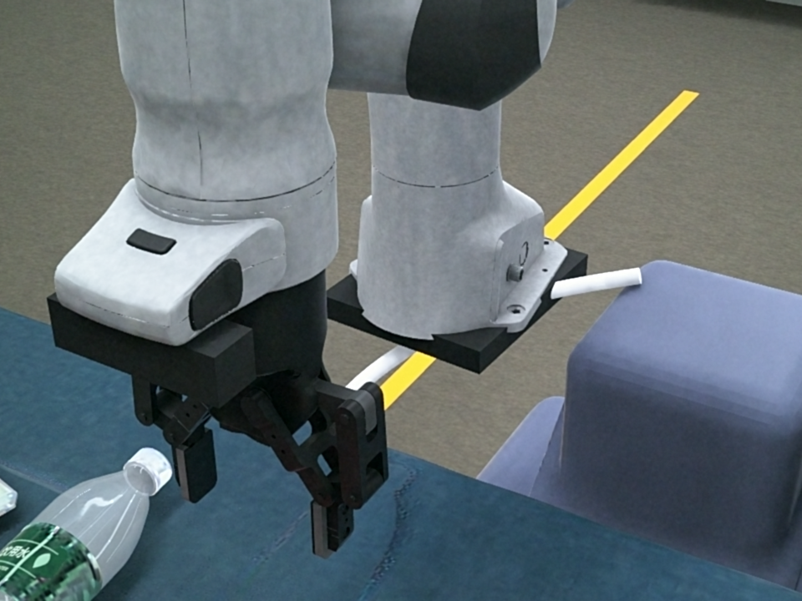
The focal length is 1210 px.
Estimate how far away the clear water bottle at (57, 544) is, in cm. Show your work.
Real size ≈ 6.3 cm
Opposite edges: (33, 519), (100, 589)
Size in the image = √((100 − 33)² + (589 − 519)²) = 97 px
Depth = focal length × real size / size in the image = 1210 × 6.3 / 97 = 78.6 cm
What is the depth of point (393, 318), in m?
1.05
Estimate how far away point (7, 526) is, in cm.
86.5
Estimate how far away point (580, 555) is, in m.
0.85
